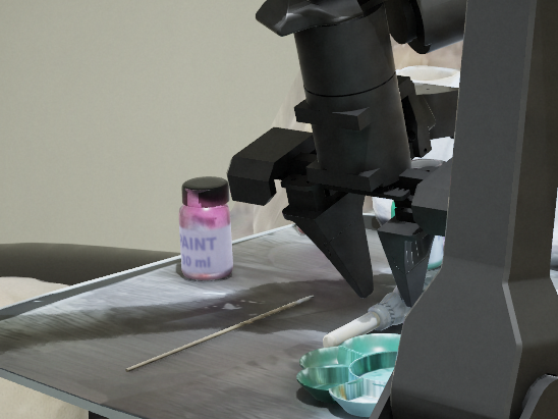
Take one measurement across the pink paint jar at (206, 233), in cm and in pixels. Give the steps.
Real size ≈ 3.4 cm
Endpoints: (180, 235), (231, 232)
Size in the image = sqrt((231 - 180)^2 + (235 - 232)^2) = 51 px
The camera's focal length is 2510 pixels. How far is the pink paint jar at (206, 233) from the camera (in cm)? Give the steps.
Depth = focal length * real size / size in the image = 2510 * 3.4 / 51 = 167.3 cm
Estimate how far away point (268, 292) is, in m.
1.682
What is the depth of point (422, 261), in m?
1.568
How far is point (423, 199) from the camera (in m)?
1.501
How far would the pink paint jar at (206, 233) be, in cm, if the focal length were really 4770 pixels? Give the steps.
Depth = focal length * real size / size in the image = 4770 * 3.4 / 51 = 318.0 cm
